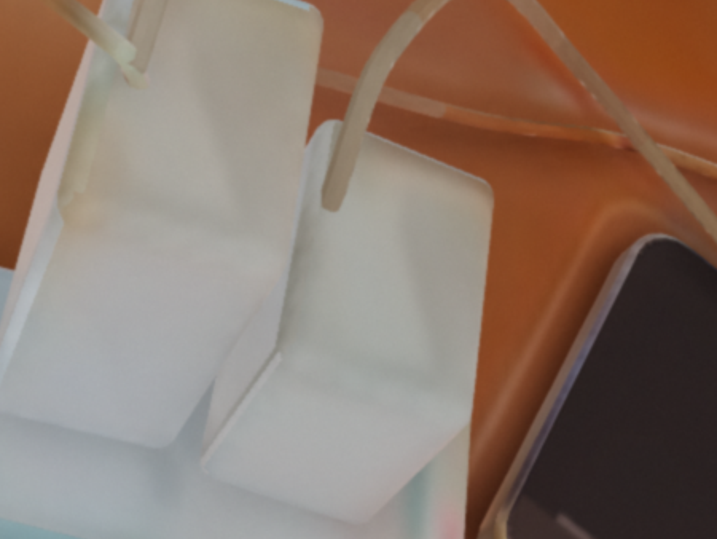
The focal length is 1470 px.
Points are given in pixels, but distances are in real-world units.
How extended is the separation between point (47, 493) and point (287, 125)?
0.068m

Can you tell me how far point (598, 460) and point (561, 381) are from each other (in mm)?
19

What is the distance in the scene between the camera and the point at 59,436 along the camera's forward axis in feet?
0.726

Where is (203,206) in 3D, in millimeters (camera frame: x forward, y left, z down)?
(180, 19, -8)

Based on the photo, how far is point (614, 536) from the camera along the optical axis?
27.7cm

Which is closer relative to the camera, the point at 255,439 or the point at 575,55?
the point at 255,439

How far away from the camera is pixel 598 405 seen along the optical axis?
0.953ft

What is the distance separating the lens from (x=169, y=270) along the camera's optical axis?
18.2 centimetres

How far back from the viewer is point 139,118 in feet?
0.602

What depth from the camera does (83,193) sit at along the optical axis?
0.175 m

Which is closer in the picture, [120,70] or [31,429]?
[120,70]

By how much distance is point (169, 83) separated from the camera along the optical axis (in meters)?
0.188

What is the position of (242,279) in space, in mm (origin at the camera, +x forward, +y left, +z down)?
(182, 14, 1)

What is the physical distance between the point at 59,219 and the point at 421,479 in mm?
92

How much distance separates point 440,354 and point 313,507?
39 mm

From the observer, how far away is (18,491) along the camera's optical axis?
0.214 m

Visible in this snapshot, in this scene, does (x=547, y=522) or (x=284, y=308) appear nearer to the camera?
(x=284, y=308)
